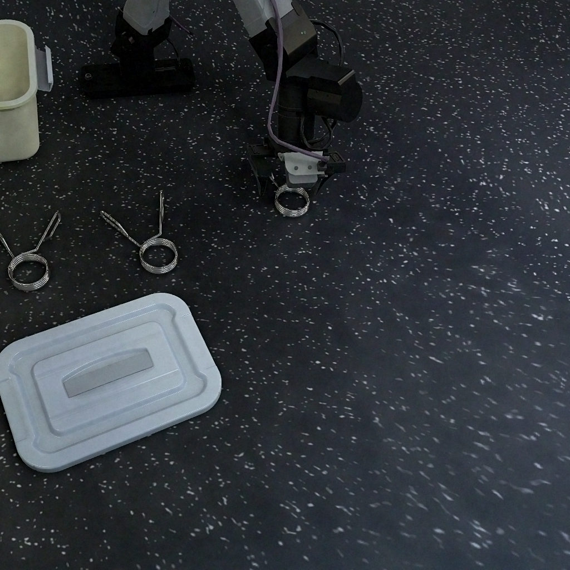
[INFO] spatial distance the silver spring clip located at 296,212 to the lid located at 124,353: 36 cm
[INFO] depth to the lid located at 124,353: 105 cm
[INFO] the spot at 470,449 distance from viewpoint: 102 cm
